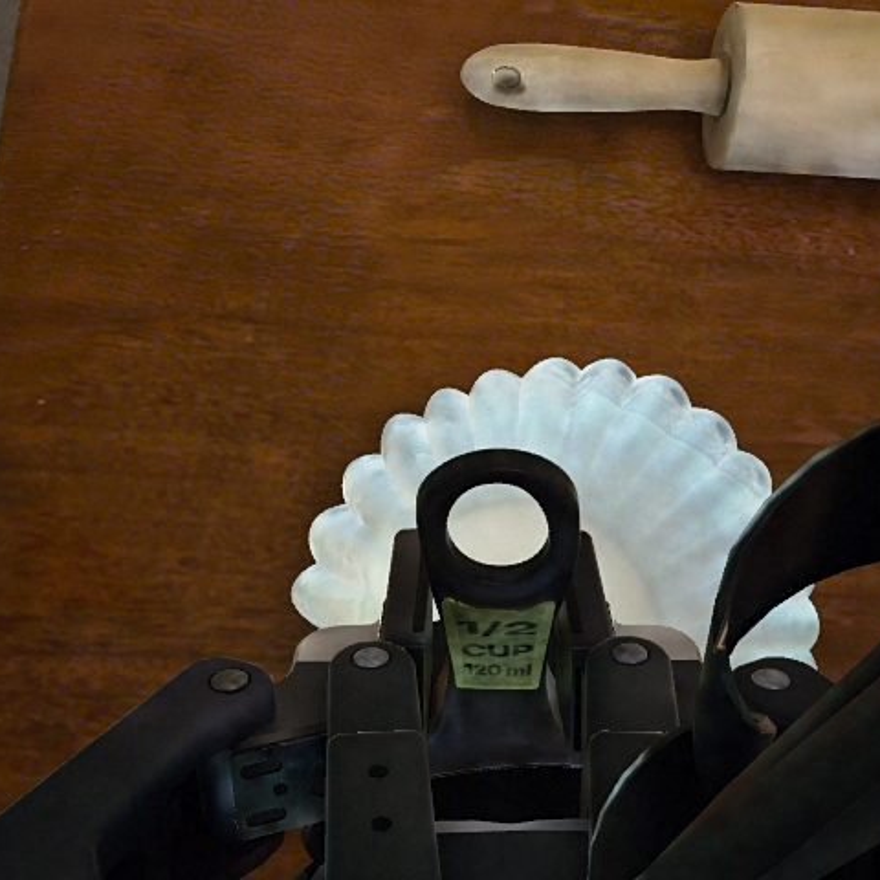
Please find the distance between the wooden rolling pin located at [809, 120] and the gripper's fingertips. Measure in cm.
27.8
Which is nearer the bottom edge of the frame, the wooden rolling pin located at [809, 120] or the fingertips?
the fingertips
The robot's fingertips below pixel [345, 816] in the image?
no
